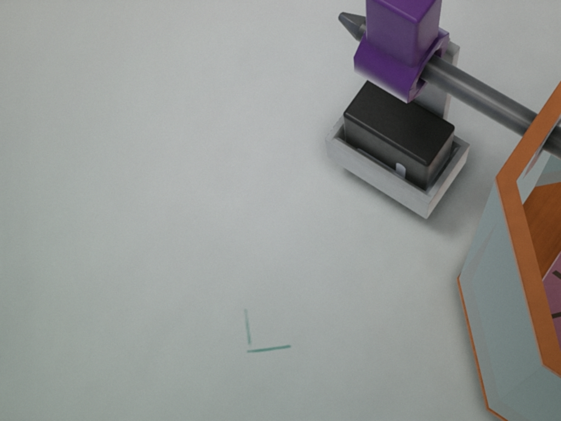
Say which is nearer to the lens: the spot at pixel column 310, row 381 or the rod near column 511, row 114. Reply in plain English. -> The rod near column 511, row 114, by the look of it.
Determine whether the spot at pixel column 220, row 63 is located at a distance greater than 8 inches from the camera. Return a boolean. -> True
Could you estimate how far the spot at pixel column 379, row 361 is from the camera? Reply in plain English. -> Its depth is about 11.6 inches.
How far from the camera would you say the spot at pixel column 20, row 414 is? Reply in plain English. -> Looks like 11.8 inches.
What distance separates the spot at pixel column 441, row 345 from the camera? Reply in plain English. -> The spot at pixel column 441, row 345 sits about 11.6 inches away.
